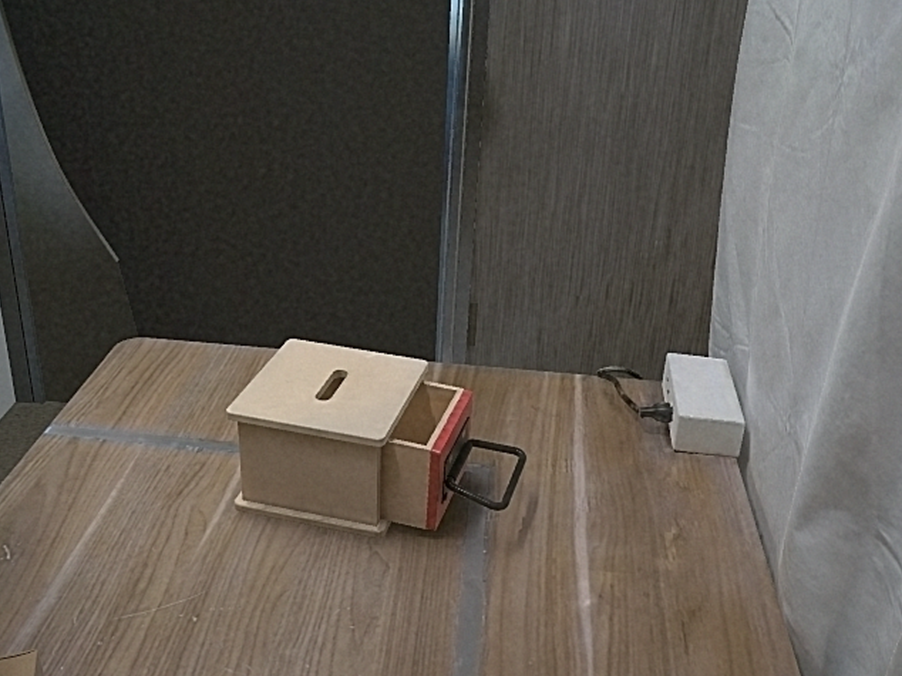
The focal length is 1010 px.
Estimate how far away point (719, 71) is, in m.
2.226
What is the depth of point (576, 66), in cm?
223.7
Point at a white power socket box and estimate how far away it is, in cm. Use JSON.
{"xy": [699, 387], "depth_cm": 112.1}
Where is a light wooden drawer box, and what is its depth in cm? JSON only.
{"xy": [315, 431], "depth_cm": 89.3}
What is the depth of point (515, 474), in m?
0.952
